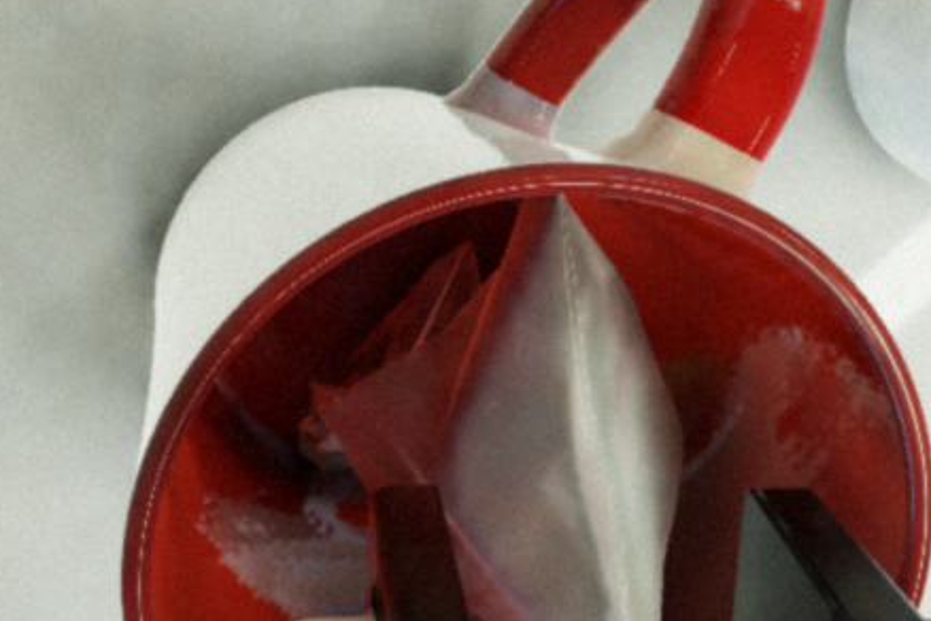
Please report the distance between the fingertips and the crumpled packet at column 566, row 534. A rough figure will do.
about 2 cm

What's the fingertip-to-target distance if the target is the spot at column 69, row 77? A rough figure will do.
about 13 cm

